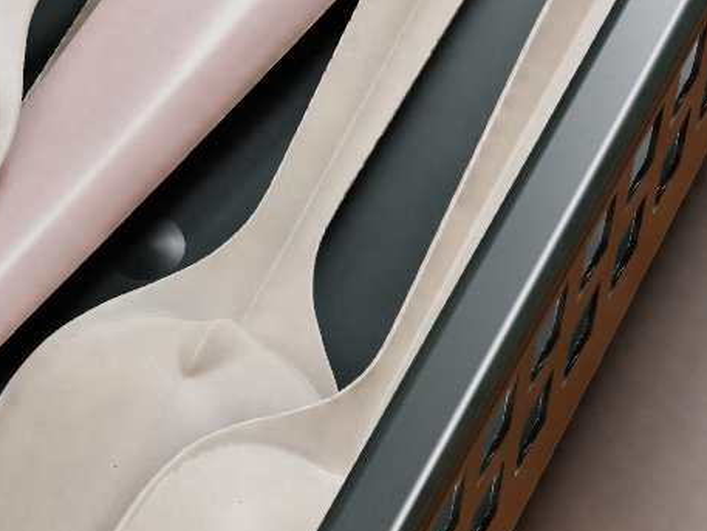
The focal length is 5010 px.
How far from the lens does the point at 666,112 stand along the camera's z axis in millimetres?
500

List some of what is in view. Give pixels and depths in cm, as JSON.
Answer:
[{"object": "pale pink spoon", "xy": [153, 58], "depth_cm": 53.6}]

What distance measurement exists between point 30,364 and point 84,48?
0.038 meters

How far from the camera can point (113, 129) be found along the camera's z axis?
1.742 ft

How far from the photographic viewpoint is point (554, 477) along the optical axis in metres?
0.525

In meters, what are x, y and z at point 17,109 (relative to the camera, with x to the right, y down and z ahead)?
(-0.035, -0.017, 0.529)

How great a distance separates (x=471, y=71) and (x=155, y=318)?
51mm

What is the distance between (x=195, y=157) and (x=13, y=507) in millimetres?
56

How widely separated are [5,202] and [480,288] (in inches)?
4.22

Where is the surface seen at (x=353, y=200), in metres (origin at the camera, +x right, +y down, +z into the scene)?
(0.000, -0.007, 0.542)

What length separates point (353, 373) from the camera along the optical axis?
1.731 ft

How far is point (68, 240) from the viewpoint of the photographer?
525 mm

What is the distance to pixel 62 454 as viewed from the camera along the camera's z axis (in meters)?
0.507

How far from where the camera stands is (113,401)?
509 millimetres

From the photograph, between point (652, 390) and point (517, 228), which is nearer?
point (517, 228)

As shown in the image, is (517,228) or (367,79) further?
(367,79)

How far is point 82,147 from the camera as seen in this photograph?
52.9 centimetres
